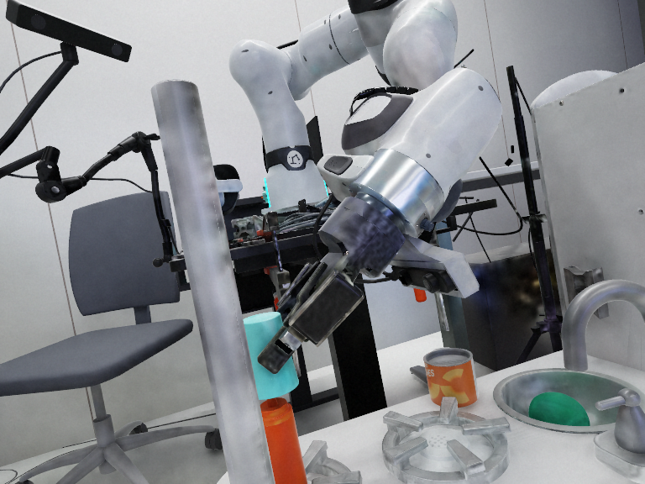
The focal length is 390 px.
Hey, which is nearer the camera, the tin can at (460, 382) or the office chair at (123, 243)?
tin can
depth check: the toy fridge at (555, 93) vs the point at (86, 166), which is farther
point at (86, 166)
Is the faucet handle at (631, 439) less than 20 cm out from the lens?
no
